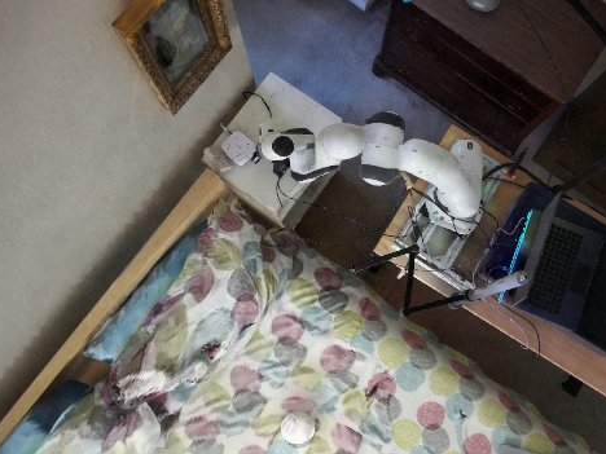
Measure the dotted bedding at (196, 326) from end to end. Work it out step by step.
Real size ≈ 74.5 cm
Endpoints: (150, 399), (256, 232)
Size in the image = √((256 - 150)² + (399 - 232)²) = 198 px
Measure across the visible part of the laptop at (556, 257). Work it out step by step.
Real size ≈ 27.8 cm
Endpoints: (519, 242), (594, 272)
Size in the image = √((594 - 519)² + (272 - 242)²) = 81 px
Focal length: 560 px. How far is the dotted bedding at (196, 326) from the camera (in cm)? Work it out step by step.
Distance = focal length × real size / size in the image = 560 × 74.5 / 198 = 210.7 cm
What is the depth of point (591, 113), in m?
2.335
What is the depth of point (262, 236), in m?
2.374
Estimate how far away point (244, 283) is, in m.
2.172
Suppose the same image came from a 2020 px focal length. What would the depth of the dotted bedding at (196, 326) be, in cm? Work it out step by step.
Distance = focal length × real size / size in the image = 2020 × 74.5 / 198 = 760.1 cm
